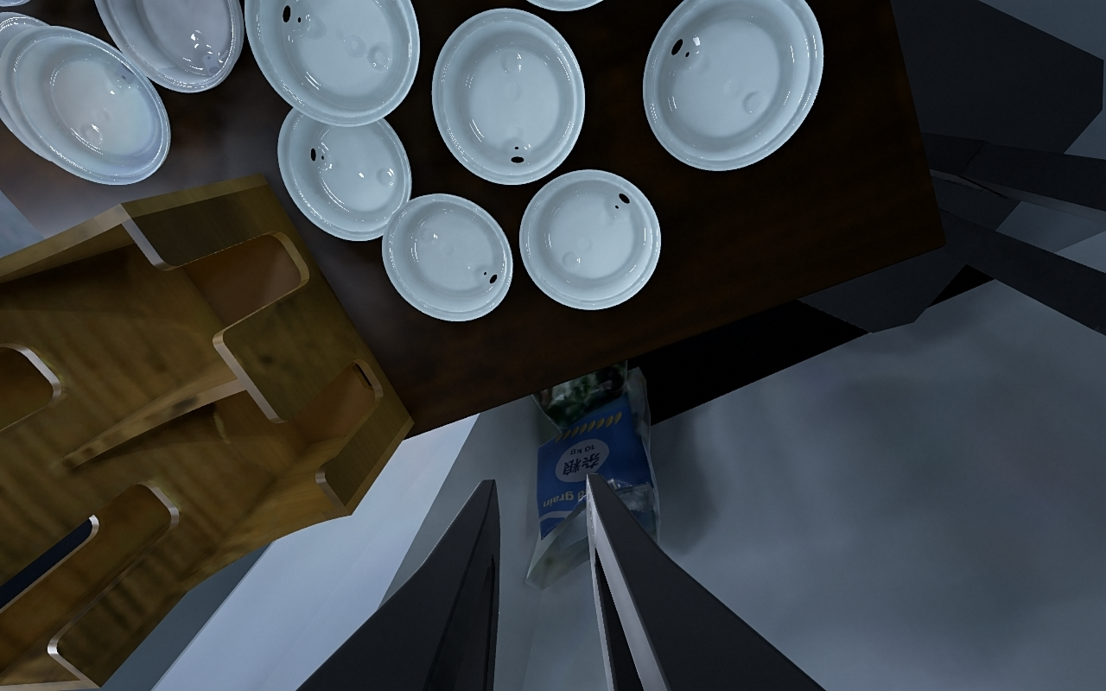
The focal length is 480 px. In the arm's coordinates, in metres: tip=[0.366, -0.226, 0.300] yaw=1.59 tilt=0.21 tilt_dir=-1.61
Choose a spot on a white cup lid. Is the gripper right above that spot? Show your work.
White cup lid: pixel (753, 55)
Going straight down, the gripper lands at: (608, 231)
Offset right in the picture ≈ 0.077 m
Offset up in the picture ≈ 0.097 m
Picture right, in the arm's axes = (cos(yaw), sin(yaw)) = (cos(1.59), sin(1.59)) = (-0.019, 1.000)
Picture up, in the arm's axes = (-sin(yaw), cos(yaw)) = (-1.000, -0.019)
Move = offset right × picture right + offset up × picture up = 0.077 × (-0.019, 1.000) + 0.097 × (-1.000, -0.019) = (-0.098, 0.075) m
Goal = tip + move = (0.366, -0.226) + (-0.098, 0.075) = (0.268, -0.151) m
Length of the move = √((-0.098)² + 0.075²) = 0.123 m
Lined up (within 0.02 m)? 0.123 ≥ 0.02, so no
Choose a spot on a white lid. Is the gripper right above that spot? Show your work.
White lid: pixel (70, 76)
Going straight down, the gripper lands at: (608, 231)
Offset right in the picture ≈ -0.344 m
Offset up in the picture ≈ 0.102 m
Picture right, in the arm's axes = (cos(yaw), sin(yaw)) = (cos(1.59), sin(1.59)) = (-0.019, 1.000)
Picture up, in the arm's axes = (-sin(yaw), cos(yaw)) = (-1.000, -0.019)
Move = offset right × picture right + offset up × picture up = -0.344 × (-0.019, 1.000) + 0.102 × (-1.000, -0.019) = (-0.095, -0.346) m
Goal = tip + move = (0.366, -0.226) + (-0.095, -0.346) = (0.271, -0.572) m
Length of the move = √((-0.095)² + (-0.346)²) = 0.359 m
Lined up (within 0.02 m)? 0.359 ≥ 0.02, so no
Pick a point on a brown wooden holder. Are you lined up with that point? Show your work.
Brown wooden holder: pixel (160, 342)
Going straight down, the gripper lands at: (608, 231)
Offset right in the picture ≈ -0.322 m
Offset up in the picture ≈ -0.071 m
Picture right, in the arm's axes = (cos(yaw), sin(yaw)) = (cos(1.59), sin(1.59)) = (-0.019, 1.000)
Picture up, in the arm's axes = (-sin(yaw), cos(yaw)) = (-1.000, -0.019)
Move = offset right × picture right + offset up × picture up = -0.322 × (-0.019, 1.000) + (-0.071) × (-1.000, -0.019) = (0.077, -0.321) m
Goal = tip + move = (0.366, -0.226) + (0.077, -0.321) = (0.443, -0.547) m
Length of the move = √(0.077² + (-0.321)²) = 0.330 m
Lined up (within 0.02 m)? 0.330 ≥ 0.02, so no
